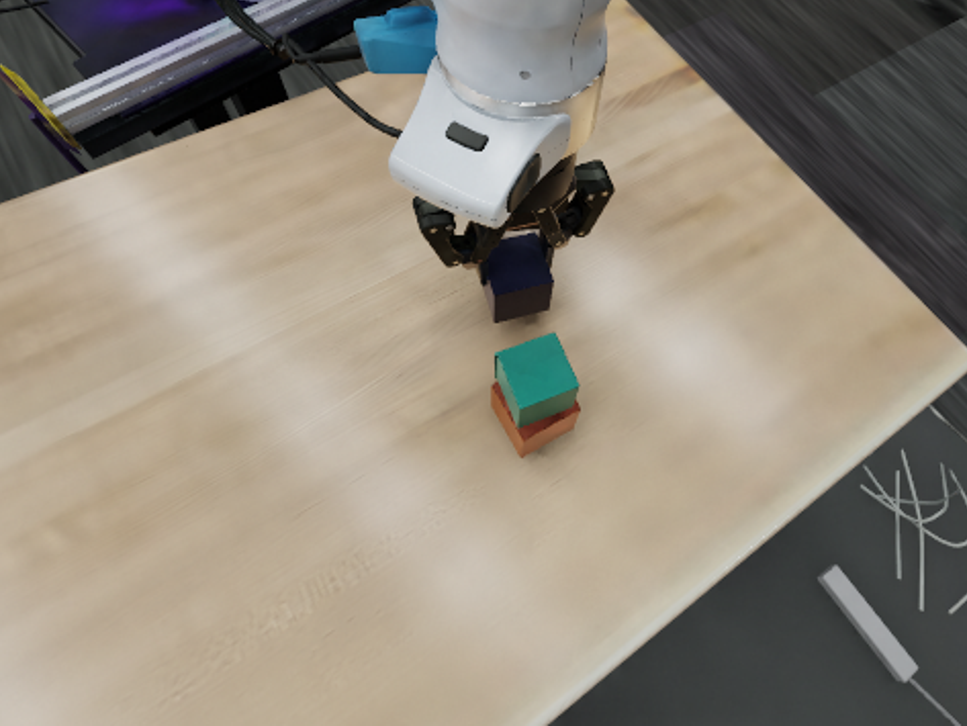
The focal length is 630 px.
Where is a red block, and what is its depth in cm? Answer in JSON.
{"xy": [542, 434], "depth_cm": 46.7}
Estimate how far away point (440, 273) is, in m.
0.56
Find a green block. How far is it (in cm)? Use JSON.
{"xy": [546, 393], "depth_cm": 42.1}
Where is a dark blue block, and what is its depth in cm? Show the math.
Location: (512, 273)
Edges: (506, 237), (525, 314)
Apparent span = sqrt((525 - 506)**2 + (314 - 237)**2) = 79 px
Physical span ~ 6.6 cm
Distance from the camera = focal length * physical span / apparent span = 630 * 6.6 / 79 = 52.6 cm
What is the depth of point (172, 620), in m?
0.42
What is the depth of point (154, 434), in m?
0.47
